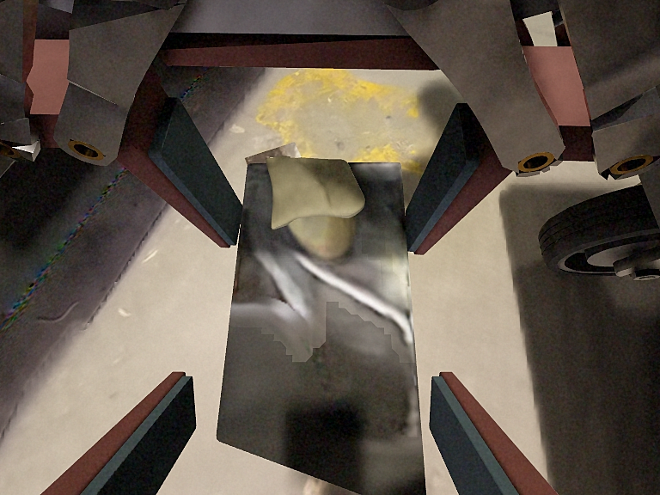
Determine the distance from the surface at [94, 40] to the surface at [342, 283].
9.6 centimeters
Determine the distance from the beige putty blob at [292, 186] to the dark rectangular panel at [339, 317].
5.8 centimeters
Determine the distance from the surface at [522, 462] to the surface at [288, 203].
10.7 centimeters
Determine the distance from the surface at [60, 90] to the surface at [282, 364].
9.8 centimeters
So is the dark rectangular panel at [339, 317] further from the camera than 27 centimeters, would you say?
no
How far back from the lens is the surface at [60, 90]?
6.0 centimeters
